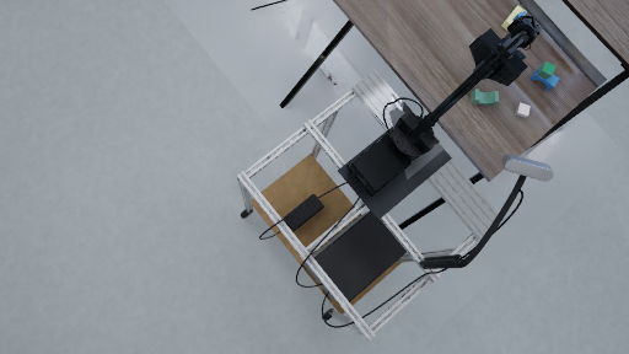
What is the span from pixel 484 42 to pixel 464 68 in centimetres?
40.1

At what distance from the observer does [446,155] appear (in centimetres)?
128.1

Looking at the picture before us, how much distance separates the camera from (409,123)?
1140 millimetres

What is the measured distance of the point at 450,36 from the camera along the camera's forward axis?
4.416 feet

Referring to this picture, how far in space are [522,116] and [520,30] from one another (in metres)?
0.29

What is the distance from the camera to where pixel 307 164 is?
1.81 metres

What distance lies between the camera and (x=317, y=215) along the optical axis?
1775mm

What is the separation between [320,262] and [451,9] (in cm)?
78.0

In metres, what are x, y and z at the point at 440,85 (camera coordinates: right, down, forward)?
(0.326, -0.237, 1.317)

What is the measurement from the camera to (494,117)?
1.31 meters

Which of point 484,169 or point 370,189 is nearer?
point 370,189

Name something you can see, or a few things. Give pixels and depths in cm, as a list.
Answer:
- blue arch block [550,81]: 131.7 cm
- green curved arch block [479,98]: 130.3 cm

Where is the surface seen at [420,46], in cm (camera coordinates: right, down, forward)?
(27.8, -34.3, 133.2)

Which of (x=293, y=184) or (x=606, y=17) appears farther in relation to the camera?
(x=293, y=184)

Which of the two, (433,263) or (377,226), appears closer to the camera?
(433,263)

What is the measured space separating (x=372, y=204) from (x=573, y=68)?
670 mm

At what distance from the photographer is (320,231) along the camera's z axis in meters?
1.76

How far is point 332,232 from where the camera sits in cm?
124.8
